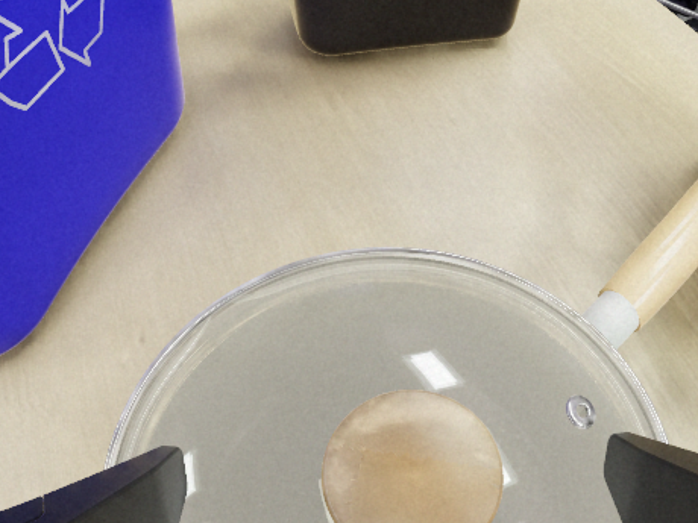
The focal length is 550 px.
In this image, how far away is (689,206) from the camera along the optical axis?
7.71 inches

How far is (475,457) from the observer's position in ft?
0.330

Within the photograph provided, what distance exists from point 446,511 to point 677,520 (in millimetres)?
42

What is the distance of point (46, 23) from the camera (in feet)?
0.632

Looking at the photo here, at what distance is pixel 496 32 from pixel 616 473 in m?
0.361

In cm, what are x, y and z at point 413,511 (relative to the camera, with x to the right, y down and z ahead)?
(1.2, 4.6, 9.5)

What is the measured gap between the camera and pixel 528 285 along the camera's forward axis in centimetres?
17.5

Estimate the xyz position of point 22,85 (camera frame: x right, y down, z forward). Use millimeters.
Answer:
(-135, -72, 193)

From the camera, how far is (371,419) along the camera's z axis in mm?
105

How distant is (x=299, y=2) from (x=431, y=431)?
32.1 centimetres

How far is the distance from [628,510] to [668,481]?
0.015m

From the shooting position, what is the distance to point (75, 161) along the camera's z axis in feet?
0.810

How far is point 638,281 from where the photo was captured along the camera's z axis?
184 mm

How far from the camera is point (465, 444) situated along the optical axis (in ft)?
0.335

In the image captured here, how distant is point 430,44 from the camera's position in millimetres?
384

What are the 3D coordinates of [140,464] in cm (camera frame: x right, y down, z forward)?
(-3.7, 3.6, 8.9)
